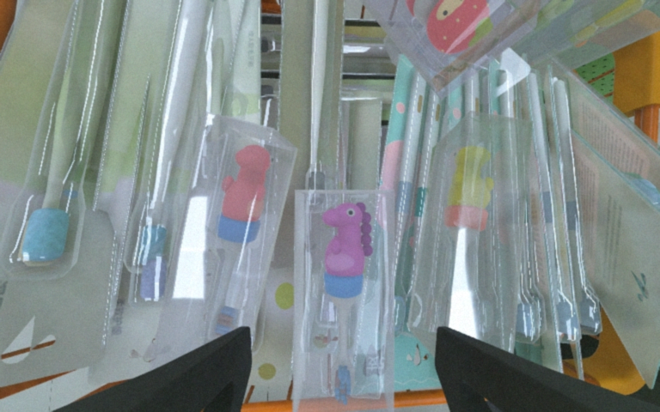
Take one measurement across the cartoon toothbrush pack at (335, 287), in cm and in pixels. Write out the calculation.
True size ≈ 5.0 cm
Edge pixels: (293, 287), (394, 287)
Apparent size = 394 - 293 = 101 px
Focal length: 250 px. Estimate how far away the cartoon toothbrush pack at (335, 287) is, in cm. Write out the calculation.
Depth = focal length · true size / apparent size = 250 · 5.0 / 101 = 12.4 cm
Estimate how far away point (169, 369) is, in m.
0.05
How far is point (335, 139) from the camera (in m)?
0.20
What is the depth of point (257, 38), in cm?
16.4
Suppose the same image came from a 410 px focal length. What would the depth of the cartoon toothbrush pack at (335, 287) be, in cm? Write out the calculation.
Depth = focal length · true size / apparent size = 410 · 5.0 / 101 = 20.3 cm
